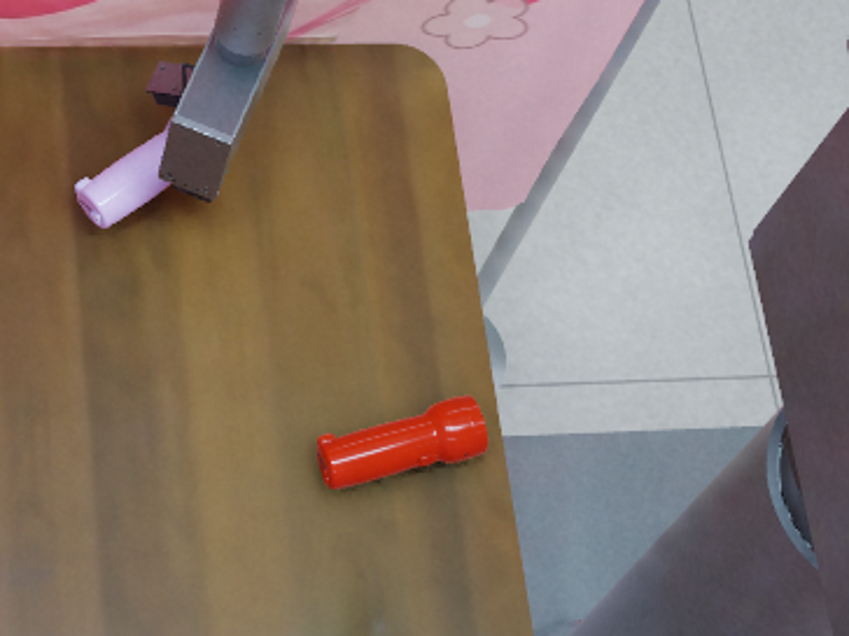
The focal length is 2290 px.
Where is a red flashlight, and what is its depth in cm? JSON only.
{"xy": [393, 455], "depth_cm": 162.4}
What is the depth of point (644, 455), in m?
2.06
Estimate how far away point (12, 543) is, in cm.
158.1
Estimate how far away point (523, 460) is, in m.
2.04
